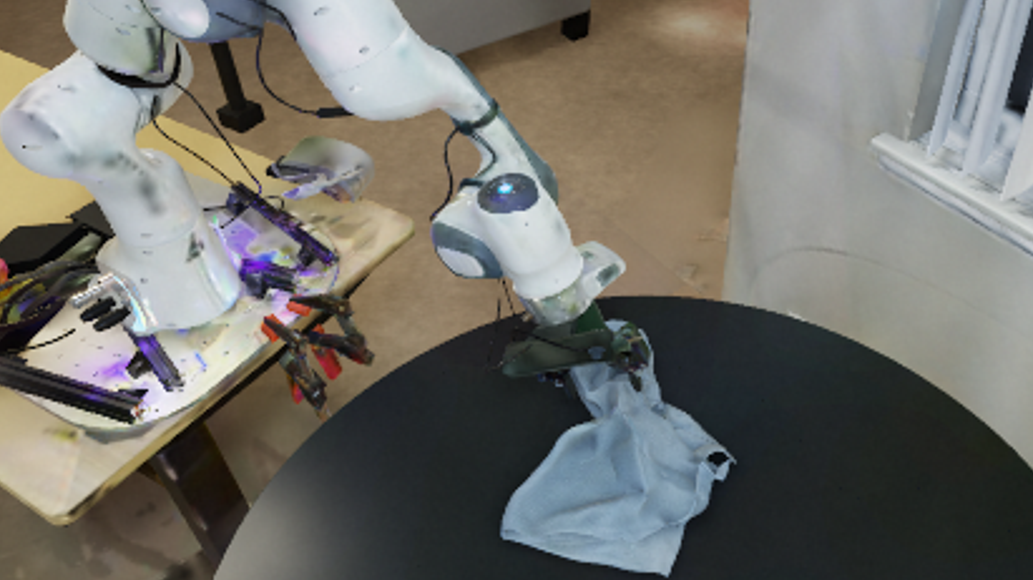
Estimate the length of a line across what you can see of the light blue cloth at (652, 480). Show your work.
Actual span ~ 20.7 cm
Endpoints: (560, 437), (705, 505)
Span in pixels = sqrt((705 - 560)**2 + (505 - 437)**2) = 160 px
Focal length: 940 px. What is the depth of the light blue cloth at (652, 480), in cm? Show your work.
Depth = focal length * actual span / span in pixels = 940 * 20.7 / 160 = 121.6 cm
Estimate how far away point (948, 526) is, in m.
1.181
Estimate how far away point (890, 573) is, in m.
1.132
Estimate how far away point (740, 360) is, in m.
1.389
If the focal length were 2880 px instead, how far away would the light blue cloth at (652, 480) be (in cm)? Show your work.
Depth = focal length * actual span / span in pixels = 2880 * 20.7 / 160 = 372.6 cm
